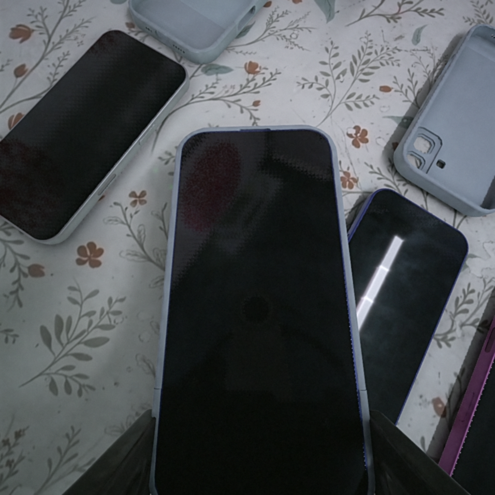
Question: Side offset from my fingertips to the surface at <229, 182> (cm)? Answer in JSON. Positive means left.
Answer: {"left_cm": 1.3}

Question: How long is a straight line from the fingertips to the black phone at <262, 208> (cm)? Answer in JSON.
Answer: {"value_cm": 8.5}

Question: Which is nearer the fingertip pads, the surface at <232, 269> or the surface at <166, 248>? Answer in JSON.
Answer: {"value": "surface at <232, 269>"}

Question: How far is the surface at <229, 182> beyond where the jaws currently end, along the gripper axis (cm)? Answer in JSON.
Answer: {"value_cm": 4.5}

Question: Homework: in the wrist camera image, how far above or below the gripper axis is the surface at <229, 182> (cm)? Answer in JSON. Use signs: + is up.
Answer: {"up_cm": 8.7}

